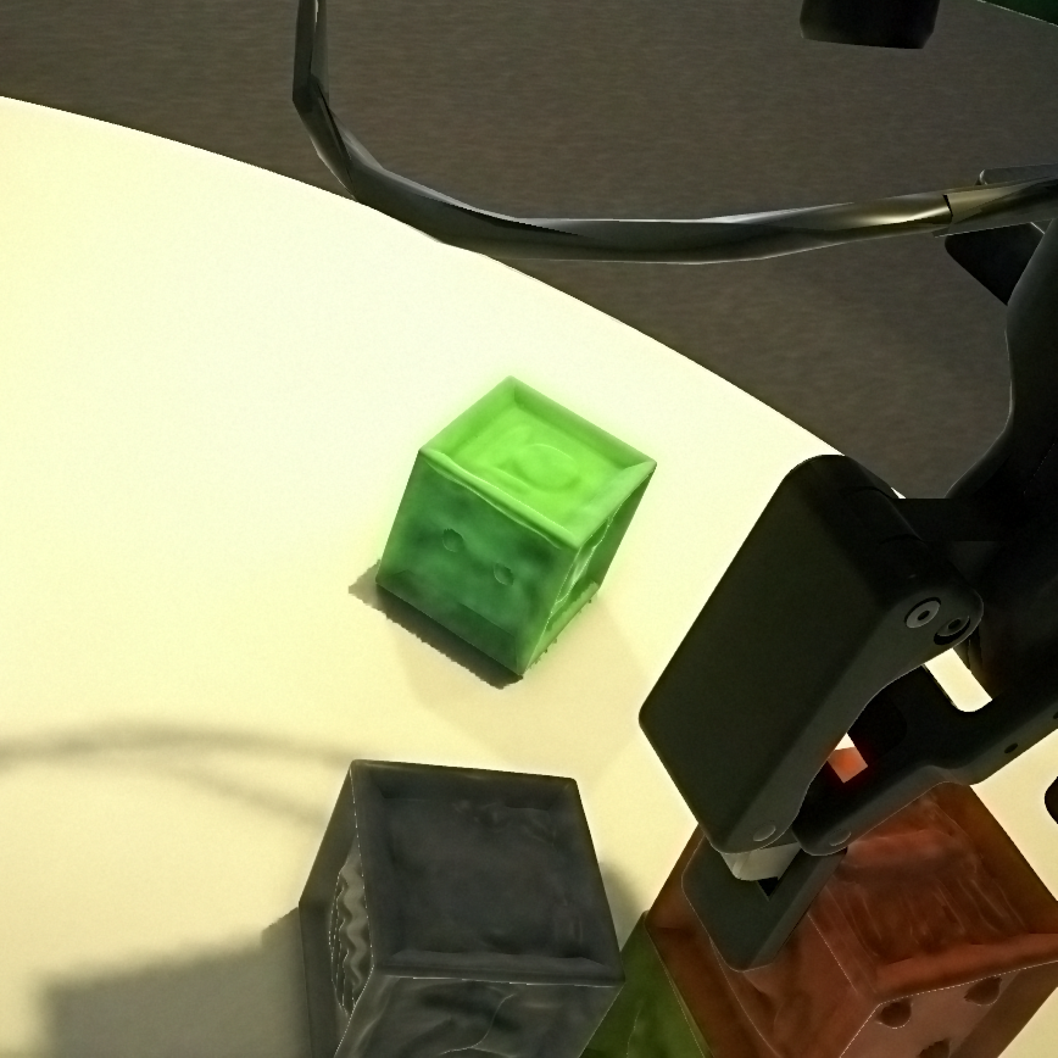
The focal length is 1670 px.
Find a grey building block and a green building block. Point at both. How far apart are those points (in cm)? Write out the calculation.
Grey building block: pixel (428, 964), depth ≈ 33.4 cm
Green building block: pixel (502, 511), depth ≈ 46.2 cm
Difference across the image ≈ 8.7 cm
Depth difference = 46.2 - 33.4 = 12.8 cm
Distance = √(difference across the image² + depth difference²) = √(8.7² + 12.8²) = 15.5 cm
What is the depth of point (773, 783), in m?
0.24
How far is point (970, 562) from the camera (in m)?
0.24
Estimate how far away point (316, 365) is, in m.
0.58
